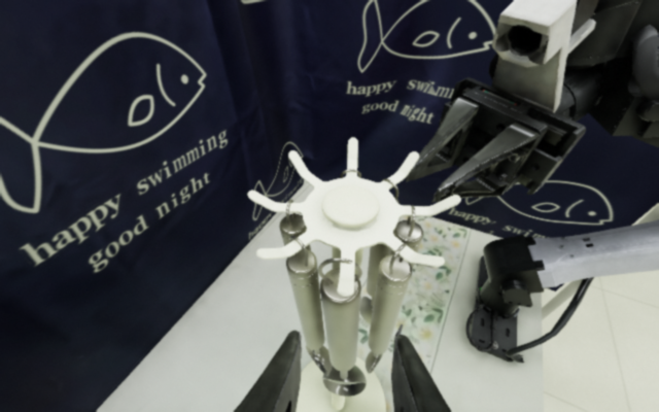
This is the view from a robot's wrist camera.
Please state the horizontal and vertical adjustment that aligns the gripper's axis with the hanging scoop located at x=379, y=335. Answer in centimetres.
right by 2.0 cm, down by 6.2 cm

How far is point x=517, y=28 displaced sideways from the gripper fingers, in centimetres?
right by 9.6 cm

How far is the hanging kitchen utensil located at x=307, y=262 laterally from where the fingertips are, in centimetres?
left by 2.0 cm

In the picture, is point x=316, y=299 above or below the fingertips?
above

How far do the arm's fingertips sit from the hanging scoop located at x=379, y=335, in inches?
3.3 in

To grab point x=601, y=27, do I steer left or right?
right

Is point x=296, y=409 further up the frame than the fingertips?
no

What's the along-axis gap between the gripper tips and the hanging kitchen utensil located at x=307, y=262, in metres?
0.036 m

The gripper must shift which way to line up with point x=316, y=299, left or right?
left

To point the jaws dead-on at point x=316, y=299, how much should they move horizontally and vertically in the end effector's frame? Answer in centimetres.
left by 1.8 cm, down by 2.7 cm

